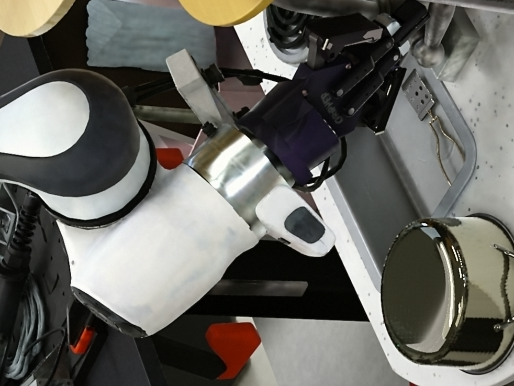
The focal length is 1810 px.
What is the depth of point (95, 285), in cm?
139.2
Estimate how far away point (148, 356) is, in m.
1.707
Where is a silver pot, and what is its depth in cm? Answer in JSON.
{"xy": [448, 278], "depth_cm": 141.3}
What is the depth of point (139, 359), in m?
1.705
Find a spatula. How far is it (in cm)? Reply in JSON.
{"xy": [427, 108], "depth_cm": 167.3}
